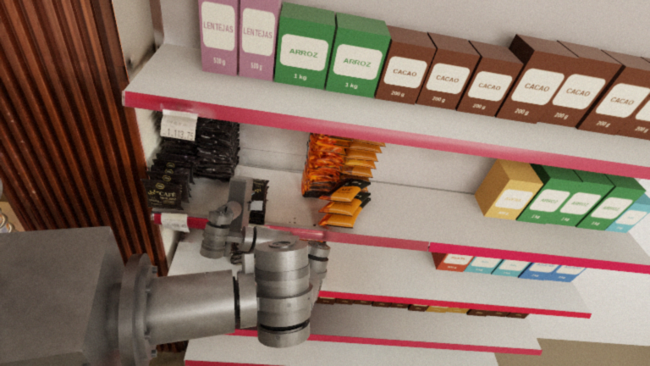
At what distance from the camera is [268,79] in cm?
98.9

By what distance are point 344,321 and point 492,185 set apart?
96.9 cm

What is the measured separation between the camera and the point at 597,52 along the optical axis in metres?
1.031

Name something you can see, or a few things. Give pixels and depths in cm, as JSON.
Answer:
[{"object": "red price rail", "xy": [410, 245], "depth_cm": 122.0}, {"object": "black coffee bag", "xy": [162, 192], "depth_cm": 107.2}]

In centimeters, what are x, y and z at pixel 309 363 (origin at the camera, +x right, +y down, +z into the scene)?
(-8.8, 100.7, 198.3)

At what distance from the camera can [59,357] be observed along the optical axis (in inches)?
14.74

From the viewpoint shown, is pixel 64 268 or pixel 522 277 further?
pixel 522 277

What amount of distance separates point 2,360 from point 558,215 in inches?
63.45

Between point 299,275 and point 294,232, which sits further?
point 294,232

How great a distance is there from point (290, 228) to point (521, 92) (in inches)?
31.66

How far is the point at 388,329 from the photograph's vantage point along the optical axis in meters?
1.781

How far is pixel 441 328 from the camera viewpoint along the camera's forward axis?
184.0 centimetres

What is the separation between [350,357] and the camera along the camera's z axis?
2047mm

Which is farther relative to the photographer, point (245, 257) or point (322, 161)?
point (322, 161)

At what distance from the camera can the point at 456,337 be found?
1816 mm

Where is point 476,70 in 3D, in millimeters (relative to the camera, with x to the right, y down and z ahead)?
(417, -308, 973)

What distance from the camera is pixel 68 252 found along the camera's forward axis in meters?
0.456

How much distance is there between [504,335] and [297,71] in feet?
5.782
